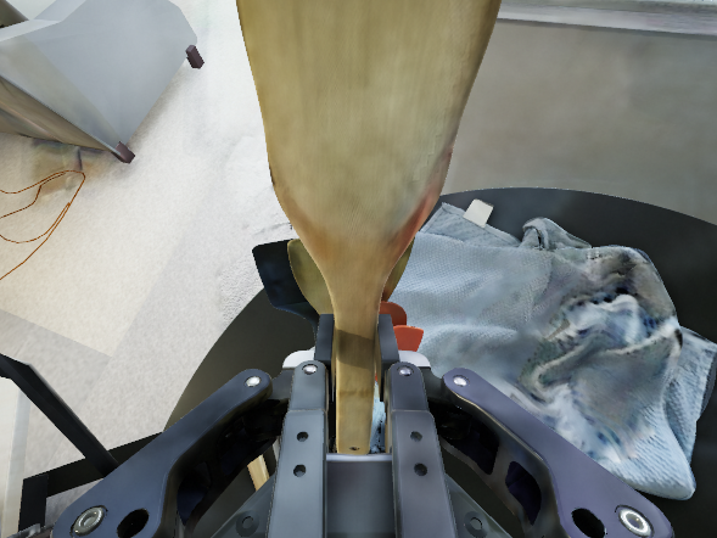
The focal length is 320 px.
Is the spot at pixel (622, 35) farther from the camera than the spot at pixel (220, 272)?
Nope.
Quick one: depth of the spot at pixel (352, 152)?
The depth is 88mm.
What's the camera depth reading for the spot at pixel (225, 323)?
Maybe 1268mm.
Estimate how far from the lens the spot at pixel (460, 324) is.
About 433mm from the camera.
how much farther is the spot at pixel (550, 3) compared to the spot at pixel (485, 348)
Estimated 103mm.
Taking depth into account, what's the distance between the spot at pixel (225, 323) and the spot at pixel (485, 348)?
Straight line: 1111mm.
